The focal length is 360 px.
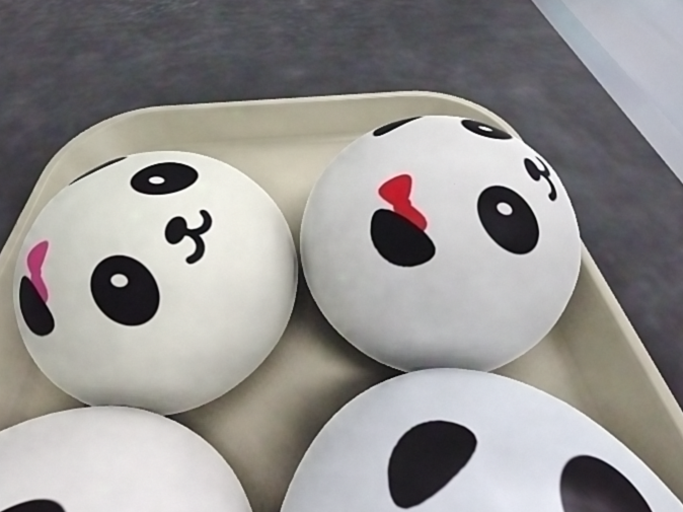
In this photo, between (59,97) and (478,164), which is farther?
(59,97)

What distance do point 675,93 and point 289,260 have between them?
19.8 cm

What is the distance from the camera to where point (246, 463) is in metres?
0.087

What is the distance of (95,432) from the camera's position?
0.058 metres

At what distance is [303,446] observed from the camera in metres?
0.090

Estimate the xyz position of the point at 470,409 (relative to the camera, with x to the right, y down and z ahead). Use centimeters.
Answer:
(1.9, 2.3, 5.7)

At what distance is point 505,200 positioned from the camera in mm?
70

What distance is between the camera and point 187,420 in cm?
9.1

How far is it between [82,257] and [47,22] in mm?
242

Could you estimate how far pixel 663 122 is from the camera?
0.530ft

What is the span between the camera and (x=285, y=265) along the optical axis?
8.8 centimetres

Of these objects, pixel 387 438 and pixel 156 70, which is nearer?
pixel 387 438

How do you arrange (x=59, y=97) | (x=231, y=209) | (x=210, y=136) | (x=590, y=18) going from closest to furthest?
(x=231, y=209) < (x=210, y=136) < (x=59, y=97) < (x=590, y=18)

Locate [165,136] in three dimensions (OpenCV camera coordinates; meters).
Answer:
(-0.073, -0.049, 0.138)

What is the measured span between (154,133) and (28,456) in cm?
12.1

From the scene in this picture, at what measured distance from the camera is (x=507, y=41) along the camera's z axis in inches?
7.84

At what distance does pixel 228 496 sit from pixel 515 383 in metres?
0.054
